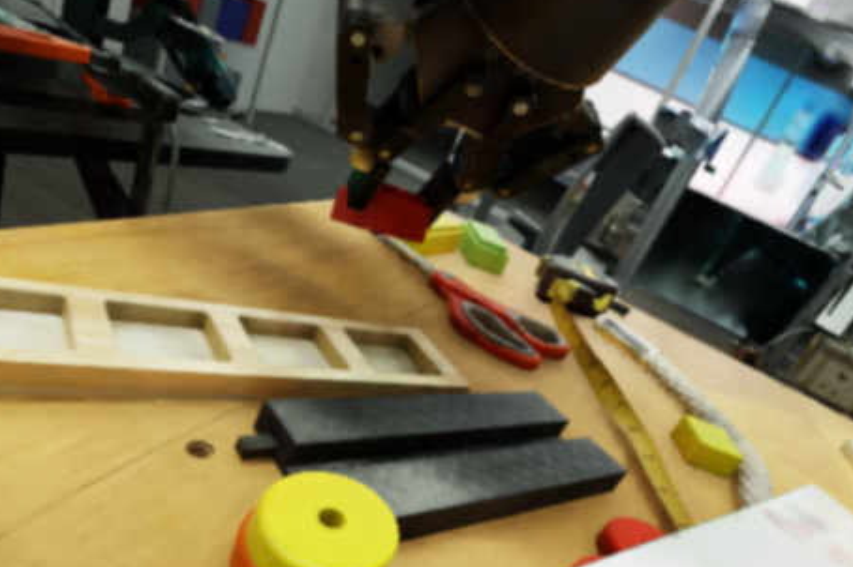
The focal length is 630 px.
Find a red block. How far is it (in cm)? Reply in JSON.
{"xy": [387, 205], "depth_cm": 31.9}
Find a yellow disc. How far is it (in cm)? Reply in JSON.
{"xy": [292, 539], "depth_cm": 14.8}
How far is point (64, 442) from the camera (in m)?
0.19
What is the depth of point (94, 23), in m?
0.61
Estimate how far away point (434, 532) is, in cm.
21.4
